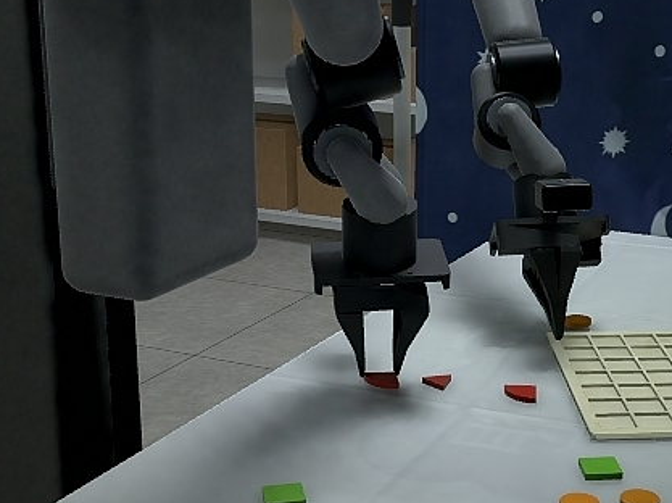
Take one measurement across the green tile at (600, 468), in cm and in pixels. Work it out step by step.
True span ≈ 2.7 cm
Edge pixels: (580, 468), (620, 468)
Span in pixels = 620 − 580 = 40 px
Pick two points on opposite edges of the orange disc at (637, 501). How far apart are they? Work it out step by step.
True span ≈ 2.6 cm
Edge pixels: (618, 501), (660, 501)
Span in pixels = 660 − 618 = 42 px
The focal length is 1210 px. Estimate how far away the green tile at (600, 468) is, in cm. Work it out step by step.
Distance from the camera = focal length × true span ÷ span in pixels = 1210 × 2.7 ÷ 40 = 81.7 cm
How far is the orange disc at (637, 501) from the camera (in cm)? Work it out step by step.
Distance from the camera = focal length × true span ÷ span in pixels = 1210 × 2.6 ÷ 42 = 74.9 cm
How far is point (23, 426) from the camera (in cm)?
105.7
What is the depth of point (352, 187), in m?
0.861
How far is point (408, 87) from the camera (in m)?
1.571
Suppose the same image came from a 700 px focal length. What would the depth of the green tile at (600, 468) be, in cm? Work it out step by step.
Distance from the camera = focal length × true span ÷ span in pixels = 700 × 2.7 ÷ 40 = 47.3 cm
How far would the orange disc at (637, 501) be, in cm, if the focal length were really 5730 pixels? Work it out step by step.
Distance from the camera = focal length × true span ÷ span in pixels = 5730 × 2.6 ÷ 42 = 354.7 cm
